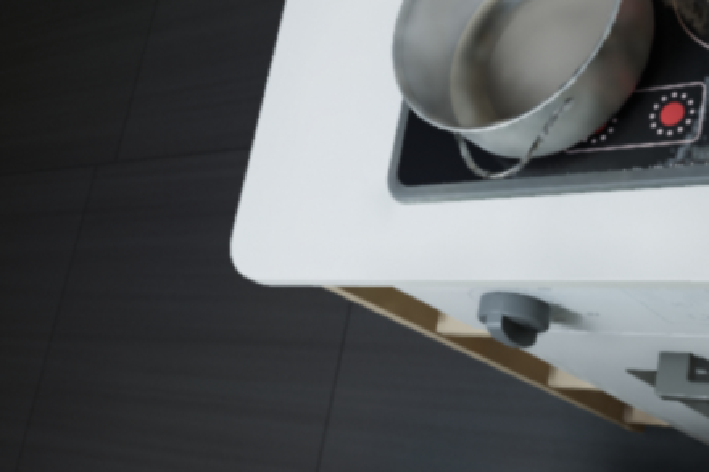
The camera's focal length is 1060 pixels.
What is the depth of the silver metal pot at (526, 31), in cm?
49.8
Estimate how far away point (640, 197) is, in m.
0.476
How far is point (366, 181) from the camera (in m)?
0.581
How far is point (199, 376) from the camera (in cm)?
144.1
